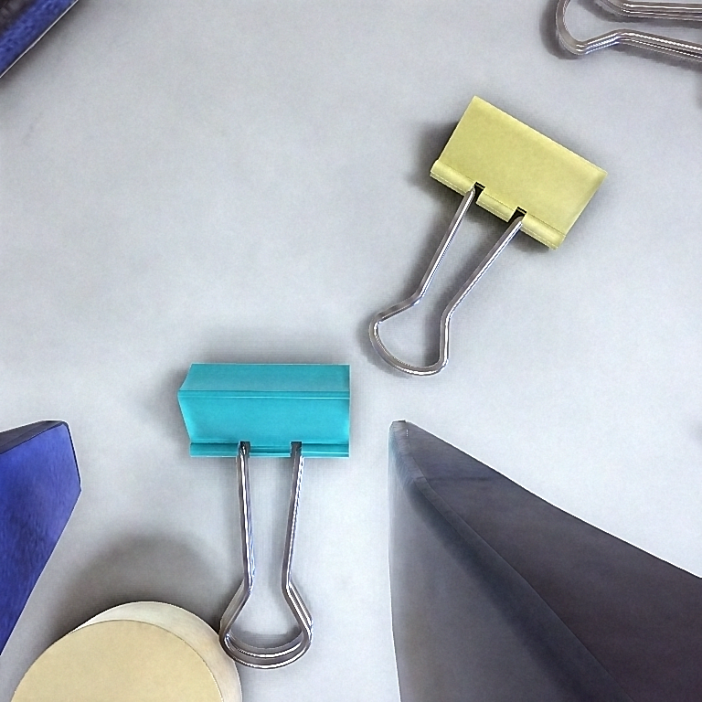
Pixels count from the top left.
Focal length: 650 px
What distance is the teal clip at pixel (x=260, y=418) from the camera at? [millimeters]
Around 103 mm.
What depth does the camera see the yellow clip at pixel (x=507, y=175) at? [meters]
Around 0.114 m.
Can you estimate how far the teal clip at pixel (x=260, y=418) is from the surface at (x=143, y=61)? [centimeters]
Around 7.4 cm.
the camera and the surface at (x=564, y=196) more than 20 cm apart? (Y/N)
N.
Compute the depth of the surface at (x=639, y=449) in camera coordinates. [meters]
Around 0.113 m.
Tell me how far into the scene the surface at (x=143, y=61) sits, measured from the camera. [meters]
Around 0.124 m.
